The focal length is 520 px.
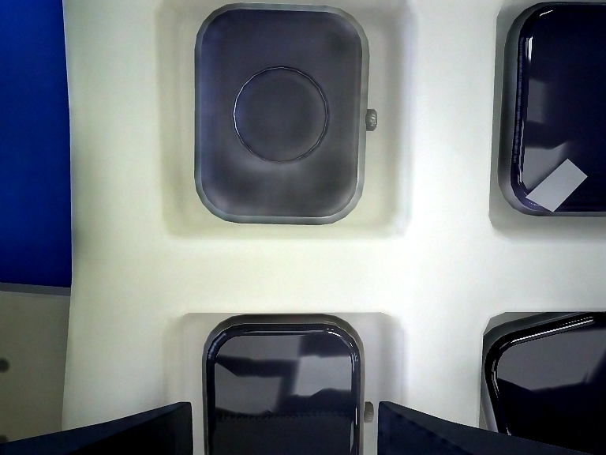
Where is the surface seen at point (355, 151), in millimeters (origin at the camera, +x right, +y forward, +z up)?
(12, 120, 18)

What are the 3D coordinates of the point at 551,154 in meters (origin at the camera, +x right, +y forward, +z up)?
(0.057, 0.120, 0.017)

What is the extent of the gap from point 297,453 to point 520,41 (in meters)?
0.110

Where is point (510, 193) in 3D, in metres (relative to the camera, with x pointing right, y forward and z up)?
(0.049, 0.124, 0.008)

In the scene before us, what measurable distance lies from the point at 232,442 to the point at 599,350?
0.302 ft

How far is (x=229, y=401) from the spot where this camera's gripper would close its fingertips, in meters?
0.015

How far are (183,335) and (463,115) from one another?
8.7 centimetres

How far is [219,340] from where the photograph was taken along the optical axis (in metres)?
0.126

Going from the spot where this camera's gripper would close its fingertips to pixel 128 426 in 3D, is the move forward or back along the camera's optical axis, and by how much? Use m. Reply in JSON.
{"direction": "back", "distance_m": 0.039}

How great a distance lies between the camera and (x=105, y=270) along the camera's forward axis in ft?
0.394

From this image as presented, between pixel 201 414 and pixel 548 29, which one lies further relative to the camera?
pixel 201 414

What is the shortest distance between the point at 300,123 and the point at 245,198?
0.070 ft

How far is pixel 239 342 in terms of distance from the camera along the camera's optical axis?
0.412 ft

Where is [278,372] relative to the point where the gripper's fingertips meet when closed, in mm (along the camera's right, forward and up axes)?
(-2, 4, 12)

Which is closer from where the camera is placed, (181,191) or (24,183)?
(181,191)

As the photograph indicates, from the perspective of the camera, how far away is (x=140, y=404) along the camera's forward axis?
0.124 m

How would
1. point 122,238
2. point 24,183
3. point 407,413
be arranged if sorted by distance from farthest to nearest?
point 24,183, point 122,238, point 407,413

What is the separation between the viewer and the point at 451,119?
0.385 feet

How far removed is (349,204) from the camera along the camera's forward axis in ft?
0.402

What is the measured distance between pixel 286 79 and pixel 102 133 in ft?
0.140

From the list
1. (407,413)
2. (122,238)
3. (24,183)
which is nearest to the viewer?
(407,413)

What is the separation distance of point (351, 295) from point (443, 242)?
2.5 cm

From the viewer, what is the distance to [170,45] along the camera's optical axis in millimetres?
122

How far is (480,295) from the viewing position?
4.83 inches

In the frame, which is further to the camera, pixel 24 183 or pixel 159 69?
pixel 24 183

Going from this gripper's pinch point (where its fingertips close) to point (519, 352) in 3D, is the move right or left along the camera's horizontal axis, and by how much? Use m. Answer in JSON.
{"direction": "right", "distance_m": 0.057}

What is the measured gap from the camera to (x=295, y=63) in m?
0.117
